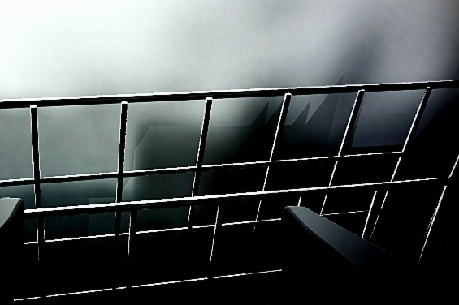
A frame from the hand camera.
How far away from the fingertips is the spot at pixel (94, 292), in centimeters?
12.1
How far is the wire basket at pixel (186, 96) from where the picture was taken, in centimeters?
18.2
Compute the up-down displacement of the spot at pixel (439, 270) from the gripper's pointing axis in the gripper's own frame. I need it in centimeters. Use signs: + is up.
-14.7
From the wrist camera, does the spot at pixel (439, 270) show up left or right of the gripper?
right
What's the along-axis gap between the gripper tips and the spot at pixel (147, 286), in centimeters?
8.9
For alignment with the wire basket, would you move the gripper left or right?
right
